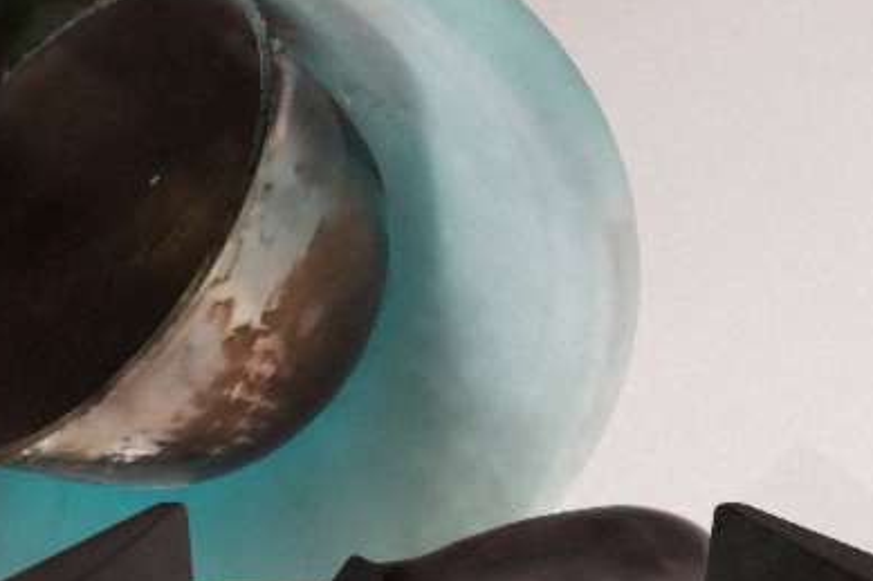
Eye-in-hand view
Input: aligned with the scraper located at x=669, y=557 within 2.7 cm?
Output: nope
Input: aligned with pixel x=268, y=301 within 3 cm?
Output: nope
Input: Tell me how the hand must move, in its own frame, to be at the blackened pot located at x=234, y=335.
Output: In the end effector's own frame, reaching the blackened pot located at x=234, y=335 takes a move of 7.3 cm left, 5.0 cm down and 18.5 cm forward.
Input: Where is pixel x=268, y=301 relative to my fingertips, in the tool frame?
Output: Measured from the fingertips in the gripper's frame, pixel x=268, y=301 lies 6.1 cm left, 3.9 cm down and 19.5 cm forward.
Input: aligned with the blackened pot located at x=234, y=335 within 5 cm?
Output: nope
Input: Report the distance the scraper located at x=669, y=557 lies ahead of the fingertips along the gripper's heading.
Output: The axial distance from the jaws to the scraper located at x=669, y=557 is 4.5 cm.
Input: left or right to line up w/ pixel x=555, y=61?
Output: The lateral correction needed for pixel x=555, y=61 is to the right.
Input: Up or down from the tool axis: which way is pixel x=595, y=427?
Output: For pointing at pixel x=595, y=427, the required vertical shift in the tool frame is down.
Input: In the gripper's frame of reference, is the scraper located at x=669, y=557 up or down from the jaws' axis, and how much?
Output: The up/down offset of the scraper located at x=669, y=557 from the tool axis, in the end effector's frame, is 3.8 cm down.
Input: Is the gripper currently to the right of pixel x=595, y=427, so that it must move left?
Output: nope
